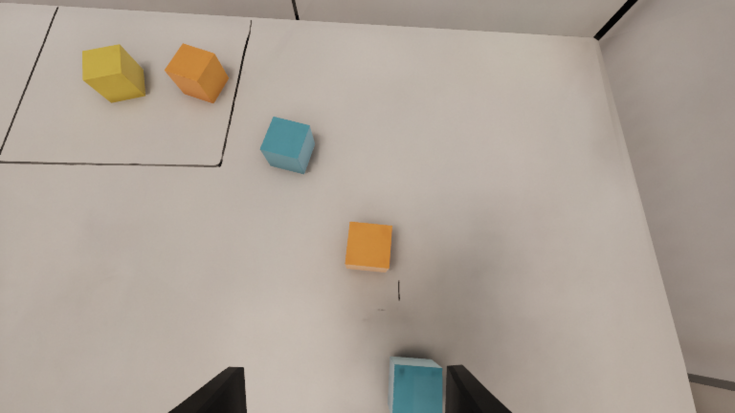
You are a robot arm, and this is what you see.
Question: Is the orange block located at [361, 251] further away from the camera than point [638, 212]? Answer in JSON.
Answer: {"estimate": false}

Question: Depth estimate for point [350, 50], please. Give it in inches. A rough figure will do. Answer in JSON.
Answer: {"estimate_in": 16}

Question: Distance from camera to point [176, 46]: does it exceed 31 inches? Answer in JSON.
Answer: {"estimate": false}

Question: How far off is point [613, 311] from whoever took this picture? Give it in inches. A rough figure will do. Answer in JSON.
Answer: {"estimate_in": 12}

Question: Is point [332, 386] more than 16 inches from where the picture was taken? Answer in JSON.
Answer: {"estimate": false}

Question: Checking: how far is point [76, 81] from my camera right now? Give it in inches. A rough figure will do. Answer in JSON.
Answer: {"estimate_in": 15}

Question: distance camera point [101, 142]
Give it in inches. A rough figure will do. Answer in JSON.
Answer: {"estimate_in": 14}

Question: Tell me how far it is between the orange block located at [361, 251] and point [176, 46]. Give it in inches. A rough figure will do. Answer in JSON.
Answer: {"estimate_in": 14}

